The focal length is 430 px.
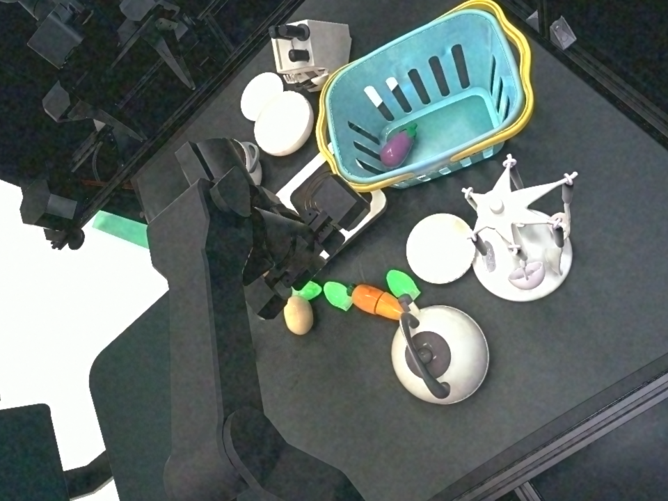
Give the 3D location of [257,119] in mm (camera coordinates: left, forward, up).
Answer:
(137, 776, 236)

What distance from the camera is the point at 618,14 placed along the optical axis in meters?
0.441

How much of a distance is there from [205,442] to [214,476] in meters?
0.016

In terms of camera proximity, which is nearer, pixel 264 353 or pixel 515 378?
pixel 515 378

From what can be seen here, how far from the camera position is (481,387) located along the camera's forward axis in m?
0.539

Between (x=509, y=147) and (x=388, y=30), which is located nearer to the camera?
(x=509, y=147)

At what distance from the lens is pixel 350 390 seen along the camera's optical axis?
0.623 metres

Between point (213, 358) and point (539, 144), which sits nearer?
point (213, 358)

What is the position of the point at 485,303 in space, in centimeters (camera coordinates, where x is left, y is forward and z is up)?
(-20.1, 55.7, -7.1)

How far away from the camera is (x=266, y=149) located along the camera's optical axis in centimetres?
76.7

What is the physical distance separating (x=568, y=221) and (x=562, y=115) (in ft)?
0.592

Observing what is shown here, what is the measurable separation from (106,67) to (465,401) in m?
0.593

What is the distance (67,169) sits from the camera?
1064 millimetres

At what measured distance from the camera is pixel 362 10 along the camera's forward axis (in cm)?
75.5

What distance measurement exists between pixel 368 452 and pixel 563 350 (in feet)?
0.968

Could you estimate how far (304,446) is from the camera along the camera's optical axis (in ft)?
2.100

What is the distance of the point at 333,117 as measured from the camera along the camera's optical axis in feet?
1.918
